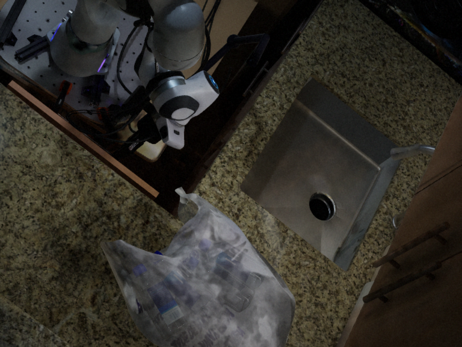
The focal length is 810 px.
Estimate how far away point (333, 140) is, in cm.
259.5
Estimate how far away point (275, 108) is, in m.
2.347
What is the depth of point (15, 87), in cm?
205.5
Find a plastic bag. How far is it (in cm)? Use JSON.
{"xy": [201, 306], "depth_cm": 178.0}
